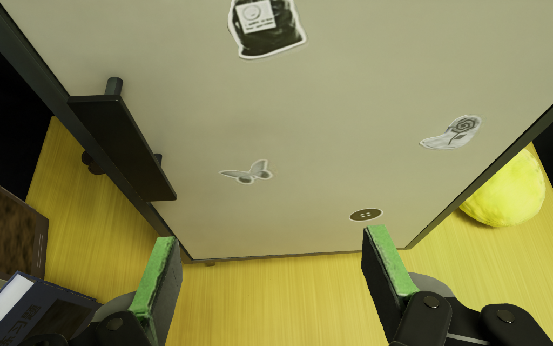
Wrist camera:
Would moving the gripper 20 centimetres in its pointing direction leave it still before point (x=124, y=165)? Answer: no
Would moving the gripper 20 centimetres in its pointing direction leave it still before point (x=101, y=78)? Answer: no
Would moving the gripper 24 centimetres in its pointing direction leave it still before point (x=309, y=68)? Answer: no
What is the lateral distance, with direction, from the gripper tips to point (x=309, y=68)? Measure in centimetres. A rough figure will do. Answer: right 3 centimetres
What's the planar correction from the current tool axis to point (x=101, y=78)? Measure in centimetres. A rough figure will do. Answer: left 11 centimetres; up 5 centimetres
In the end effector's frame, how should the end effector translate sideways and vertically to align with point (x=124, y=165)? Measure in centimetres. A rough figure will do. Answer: left 10 centimetres; down 2 centimetres
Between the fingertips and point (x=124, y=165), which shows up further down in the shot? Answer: the fingertips
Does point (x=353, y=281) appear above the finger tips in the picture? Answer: no
